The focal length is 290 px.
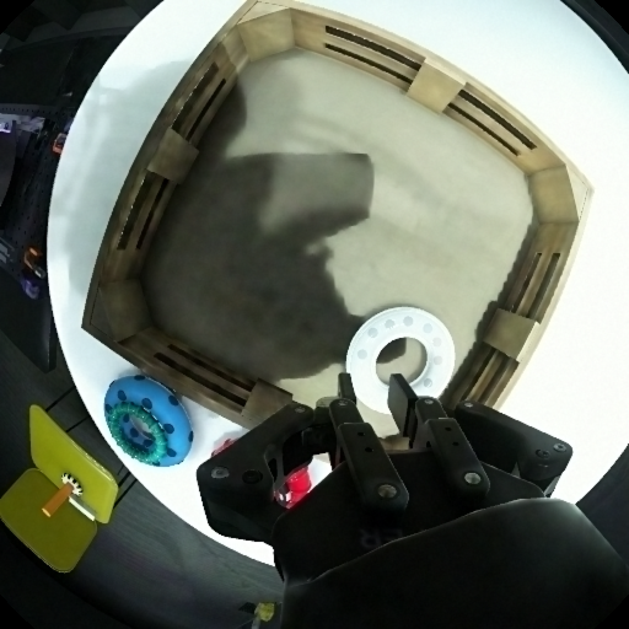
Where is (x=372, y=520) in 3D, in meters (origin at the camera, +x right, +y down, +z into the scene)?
(0.015, 0.053, 0.061)

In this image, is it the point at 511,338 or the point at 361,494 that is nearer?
the point at 361,494

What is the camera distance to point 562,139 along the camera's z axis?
175 millimetres

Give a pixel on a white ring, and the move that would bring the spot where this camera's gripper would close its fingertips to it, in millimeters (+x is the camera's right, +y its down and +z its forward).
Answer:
(370, 342), offset (5, -24, 26)

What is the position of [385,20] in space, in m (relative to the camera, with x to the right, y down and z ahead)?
(0.064, -0.268, 0.161)

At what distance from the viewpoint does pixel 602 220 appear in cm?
18.8

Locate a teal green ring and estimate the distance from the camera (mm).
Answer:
(151, 455), 209 mm

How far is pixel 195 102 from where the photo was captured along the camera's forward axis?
0.15 m

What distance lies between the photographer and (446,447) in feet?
0.26

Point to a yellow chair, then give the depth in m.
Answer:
[54,461], 0.685 m

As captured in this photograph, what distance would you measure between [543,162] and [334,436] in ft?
0.79

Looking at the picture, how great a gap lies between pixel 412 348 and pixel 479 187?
5.57 inches

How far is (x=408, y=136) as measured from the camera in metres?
0.18

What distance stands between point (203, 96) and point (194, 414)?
26.0cm

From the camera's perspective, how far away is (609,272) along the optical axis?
0.20 m

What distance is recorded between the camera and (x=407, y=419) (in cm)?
13.0

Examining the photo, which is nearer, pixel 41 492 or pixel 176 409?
pixel 176 409

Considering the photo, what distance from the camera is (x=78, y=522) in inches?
26.58

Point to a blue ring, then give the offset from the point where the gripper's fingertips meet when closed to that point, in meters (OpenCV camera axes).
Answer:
[170,414], offset (-0.152, 0.040, 0.043)

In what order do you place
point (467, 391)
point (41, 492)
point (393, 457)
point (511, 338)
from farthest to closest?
point (41, 492)
point (467, 391)
point (511, 338)
point (393, 457)

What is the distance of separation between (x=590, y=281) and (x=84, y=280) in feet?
1.66
